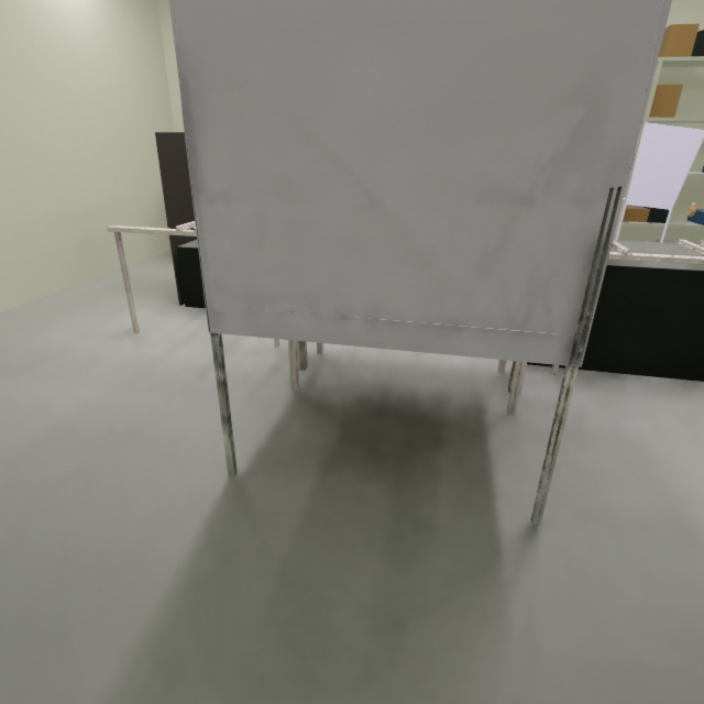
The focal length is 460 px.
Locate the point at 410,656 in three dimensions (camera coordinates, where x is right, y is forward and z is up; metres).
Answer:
(0.162, 1.255, -0.835)

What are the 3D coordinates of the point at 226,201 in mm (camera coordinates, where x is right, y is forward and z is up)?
(-396, 1437, 472)

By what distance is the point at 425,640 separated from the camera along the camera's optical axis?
50.99 inches

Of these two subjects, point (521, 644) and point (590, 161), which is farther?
point (521, 644)

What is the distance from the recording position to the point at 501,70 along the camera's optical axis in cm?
115.6

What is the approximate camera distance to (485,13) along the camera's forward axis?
1.115 metres

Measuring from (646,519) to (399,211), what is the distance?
1.479 m

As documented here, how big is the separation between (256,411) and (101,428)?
2.435 ft

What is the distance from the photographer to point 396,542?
161.3 cm

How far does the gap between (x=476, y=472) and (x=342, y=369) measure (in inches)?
45.09

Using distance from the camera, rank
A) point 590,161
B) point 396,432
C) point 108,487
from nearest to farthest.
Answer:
point 590,161, point 108,487, point 396,432

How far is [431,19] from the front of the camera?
1141 millimetres

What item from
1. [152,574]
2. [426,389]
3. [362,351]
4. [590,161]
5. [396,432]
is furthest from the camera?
[362,351]

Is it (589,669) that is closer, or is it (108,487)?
(589,669)

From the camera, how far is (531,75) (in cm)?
114.6

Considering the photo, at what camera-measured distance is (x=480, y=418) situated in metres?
2.357

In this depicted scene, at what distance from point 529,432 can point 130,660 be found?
1.837 metres

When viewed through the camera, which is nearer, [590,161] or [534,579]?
[590,161]

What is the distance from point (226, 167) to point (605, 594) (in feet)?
5.819

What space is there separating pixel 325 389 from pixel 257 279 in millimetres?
1188

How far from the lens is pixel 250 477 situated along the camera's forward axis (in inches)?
75.37

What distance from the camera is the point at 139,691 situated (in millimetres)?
1166

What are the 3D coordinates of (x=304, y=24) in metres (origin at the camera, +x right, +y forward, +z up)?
(-0.126, 1.201, 0.859)
